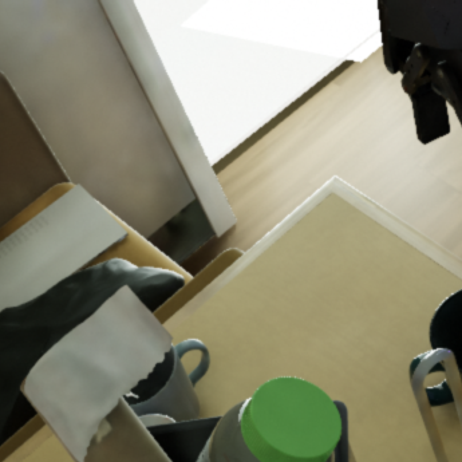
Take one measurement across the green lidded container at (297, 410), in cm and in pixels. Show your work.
True span ≈ 5.8 cm
Edges: (250, 398), (331, 452)
Span in the image = √((331 − 250)² + (452 − 398)²) = 97 px
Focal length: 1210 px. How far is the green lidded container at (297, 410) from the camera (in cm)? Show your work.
Depth = focal length × true span / span in the image = 1210 × 5.8 / 97 = 72.4 cm
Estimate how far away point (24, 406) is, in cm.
162.6
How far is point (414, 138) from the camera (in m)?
2.50
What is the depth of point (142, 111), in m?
2.17
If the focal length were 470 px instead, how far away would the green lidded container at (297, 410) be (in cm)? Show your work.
Depth = focal length × true span / span in the image = 470 × 5.8 / 97 = 28.1 cm
